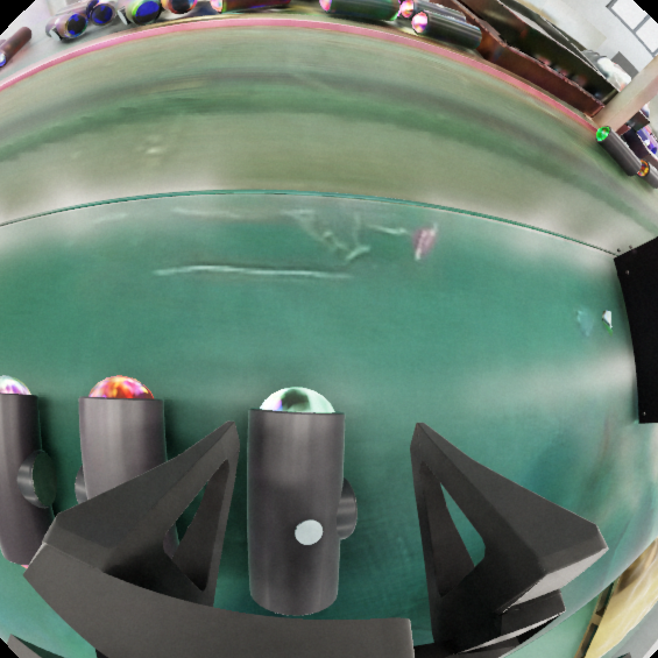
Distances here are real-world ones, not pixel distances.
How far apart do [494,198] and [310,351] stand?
7.97 inches

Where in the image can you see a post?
(607, 119)

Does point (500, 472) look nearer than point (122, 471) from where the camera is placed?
No

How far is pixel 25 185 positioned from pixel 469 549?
0.448 meters

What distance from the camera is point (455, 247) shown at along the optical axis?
20.0cm

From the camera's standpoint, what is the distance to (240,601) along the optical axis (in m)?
0.126

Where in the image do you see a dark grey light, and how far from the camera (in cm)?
(618, 148), 30.1 cm

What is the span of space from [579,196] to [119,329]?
1.513 feet

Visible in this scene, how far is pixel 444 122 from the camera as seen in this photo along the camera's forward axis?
23.6 cm

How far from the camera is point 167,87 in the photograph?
0.197 meters

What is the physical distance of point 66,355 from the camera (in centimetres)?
14.0

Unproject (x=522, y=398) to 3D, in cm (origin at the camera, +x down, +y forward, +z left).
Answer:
(4.8, 18.4, -13.5)

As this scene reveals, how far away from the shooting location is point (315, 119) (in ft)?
0.684

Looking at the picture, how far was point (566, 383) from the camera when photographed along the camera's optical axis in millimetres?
194

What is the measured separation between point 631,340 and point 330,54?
1.488 feet

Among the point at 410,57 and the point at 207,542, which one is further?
the point at 410,57

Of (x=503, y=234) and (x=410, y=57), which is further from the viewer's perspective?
(x=410, y=57)

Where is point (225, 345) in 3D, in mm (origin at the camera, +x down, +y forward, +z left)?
(9, 159, 55)

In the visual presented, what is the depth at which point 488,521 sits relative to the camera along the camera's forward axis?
51 mm

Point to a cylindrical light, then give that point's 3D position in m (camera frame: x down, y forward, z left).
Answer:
[7, 447], at (0.059, 0.089, 0.167)
